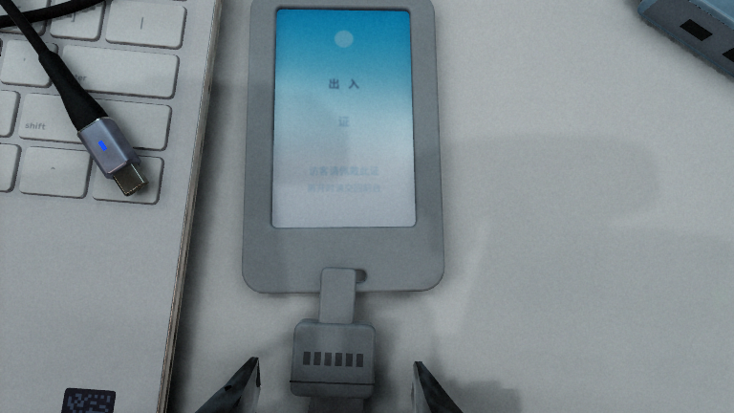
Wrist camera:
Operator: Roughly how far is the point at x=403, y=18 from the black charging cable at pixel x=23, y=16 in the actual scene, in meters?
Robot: approx 0.127 meters
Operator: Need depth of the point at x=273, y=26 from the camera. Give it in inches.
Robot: The camera is 5.1 inches from the point at x=273, y=26.
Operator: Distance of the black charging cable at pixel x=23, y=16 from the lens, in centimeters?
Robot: I'd say 11.3 centimeters.
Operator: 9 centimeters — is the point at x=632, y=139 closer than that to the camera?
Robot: No
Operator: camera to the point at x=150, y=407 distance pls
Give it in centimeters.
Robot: It's about 10.8 centimeters away.
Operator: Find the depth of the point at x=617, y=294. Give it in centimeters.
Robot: Estimated at 12.7 centimeters.
